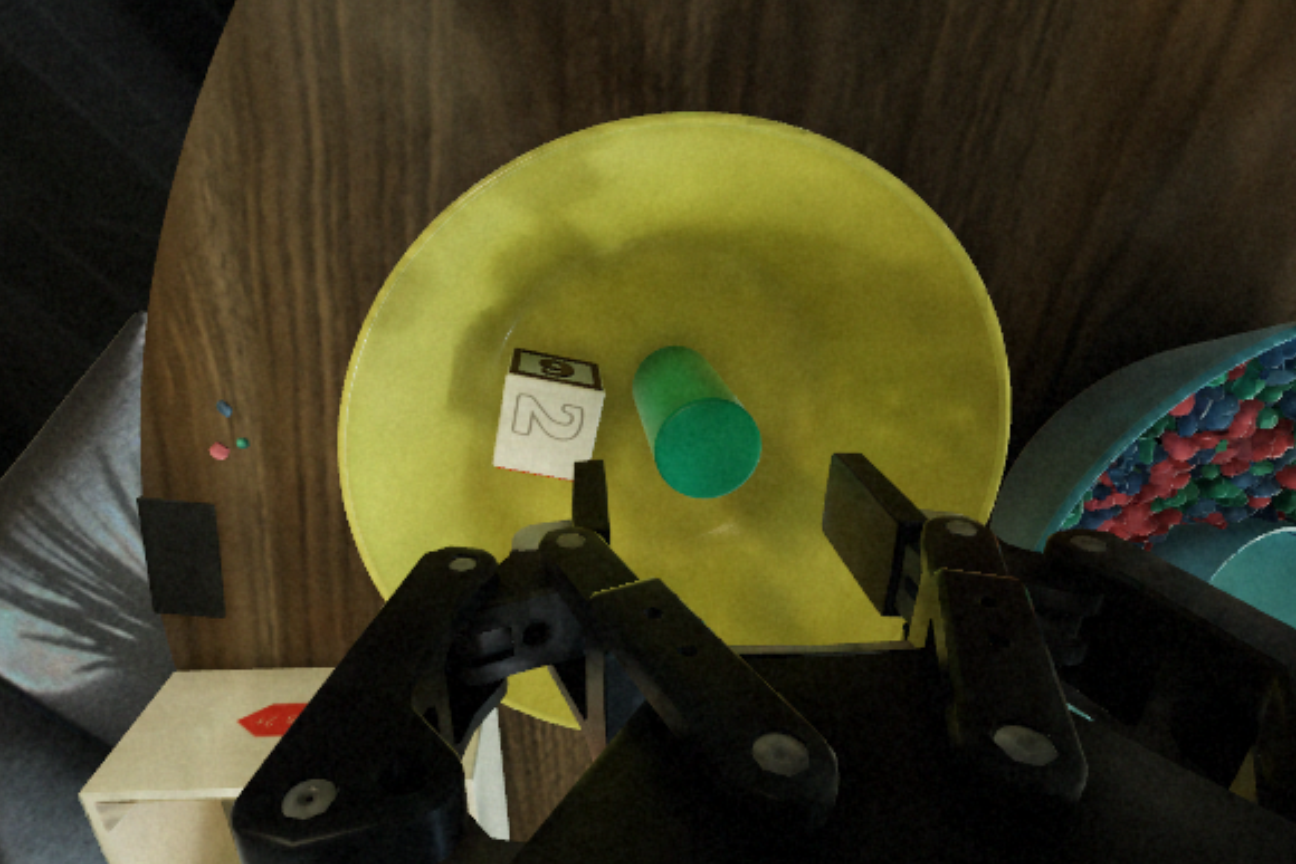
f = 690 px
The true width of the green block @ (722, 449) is 2.8 cm.
